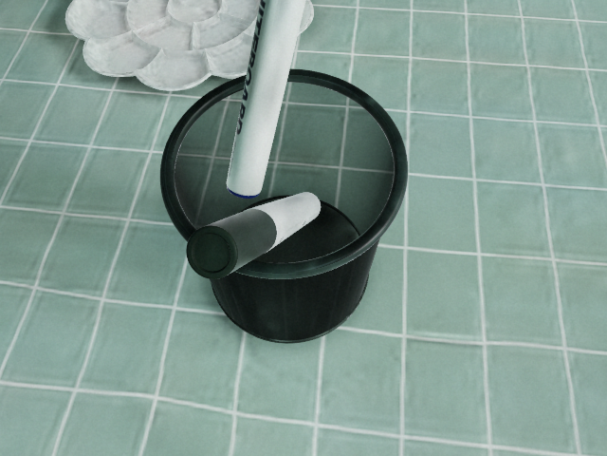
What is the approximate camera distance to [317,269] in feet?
0.50

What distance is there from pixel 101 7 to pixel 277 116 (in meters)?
0.25

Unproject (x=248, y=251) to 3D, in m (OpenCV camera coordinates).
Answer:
(-0.015, 0.006, 0.132)

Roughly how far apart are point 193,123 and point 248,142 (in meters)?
0.02

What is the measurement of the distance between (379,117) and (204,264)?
0.09 meters

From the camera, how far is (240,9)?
1.152 feet

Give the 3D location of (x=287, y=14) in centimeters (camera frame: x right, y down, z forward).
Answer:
(-0.5, -7.0, 15.8)

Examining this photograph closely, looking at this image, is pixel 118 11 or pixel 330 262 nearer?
pixel 330 262

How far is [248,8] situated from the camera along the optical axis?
352 mm

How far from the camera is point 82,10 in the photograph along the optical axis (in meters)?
0.34

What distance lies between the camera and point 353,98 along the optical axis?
18.8 cm

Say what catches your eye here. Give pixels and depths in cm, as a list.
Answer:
- white marker (260,82): 17.0 cm

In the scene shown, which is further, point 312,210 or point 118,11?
point 118,11

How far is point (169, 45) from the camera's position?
1.099 feet

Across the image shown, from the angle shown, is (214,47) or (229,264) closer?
(229,264)

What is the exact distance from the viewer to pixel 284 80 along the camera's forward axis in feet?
0.56

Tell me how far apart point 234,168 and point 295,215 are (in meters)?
0.03

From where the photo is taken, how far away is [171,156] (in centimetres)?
17.3
